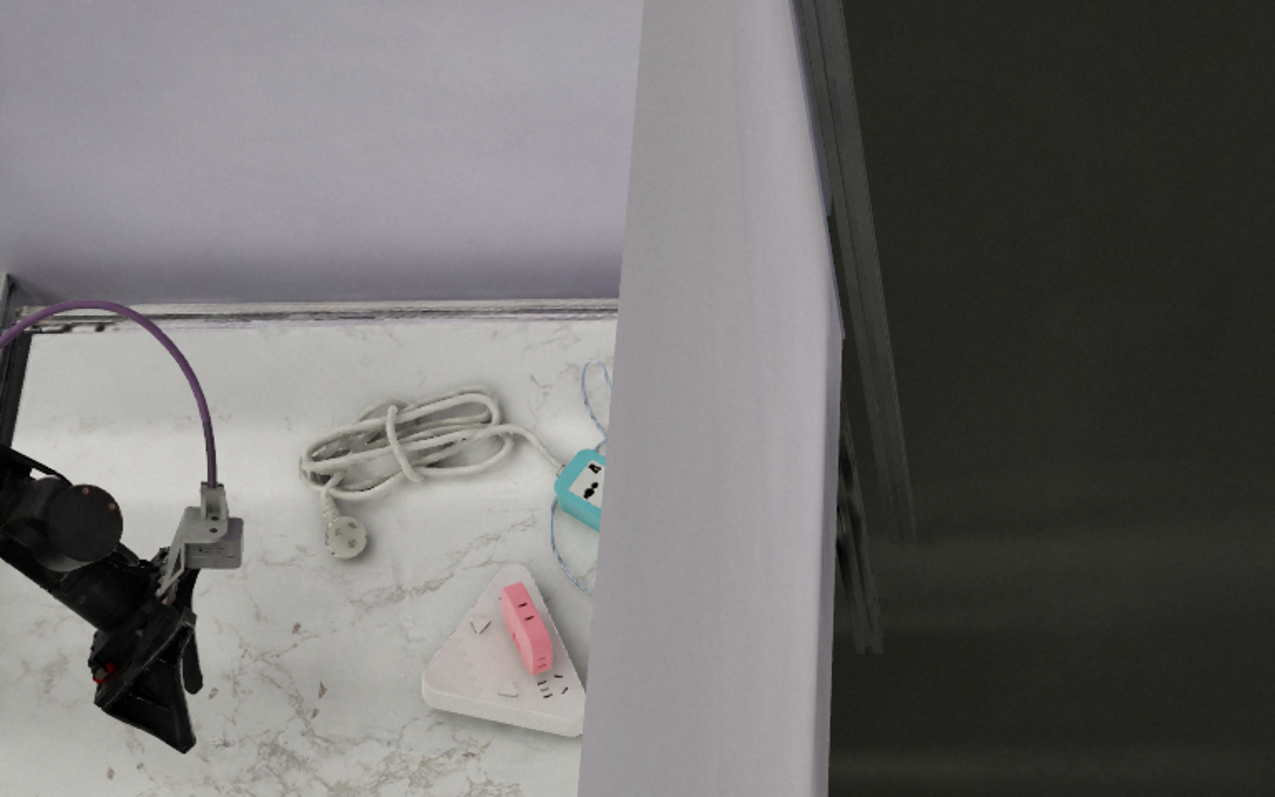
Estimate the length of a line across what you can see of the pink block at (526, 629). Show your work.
True span ≈ 7.3 cm
Opposite edges: (505, 586), (546, 669)
Span in the image = sqrt((546 - 505)^2 + (669 - 586)^2) = 93 px
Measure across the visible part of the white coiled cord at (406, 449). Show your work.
True span ≈ 17.5 cm
Opposite edges: (320, 506), (494, 393)
Span in the image = sqrt((494 - 320)^2 + (506 - 393)^2) = 207 px
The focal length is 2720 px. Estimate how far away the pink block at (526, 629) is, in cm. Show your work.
Distance = focal length * true span / span in the image = 2720 * 7.3 / 93 = 213.5 cm
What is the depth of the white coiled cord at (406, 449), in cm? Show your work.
Distance = focal length * true span / span in the image = 2720 * 17.5 / 207 = 230.0 cm
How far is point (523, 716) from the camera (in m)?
2.160
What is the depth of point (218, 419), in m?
2.374
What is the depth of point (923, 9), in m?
3.415
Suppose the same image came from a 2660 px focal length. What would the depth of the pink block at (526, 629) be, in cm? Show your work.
Distance = focal length * true span / span in the image = 2660 * 7.3 / 93 = 208.8 cm
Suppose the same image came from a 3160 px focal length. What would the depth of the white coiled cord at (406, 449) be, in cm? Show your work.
Distance = focal length * true span / span in the image = 3160 * 17.5 / 207 = 267.1 cm
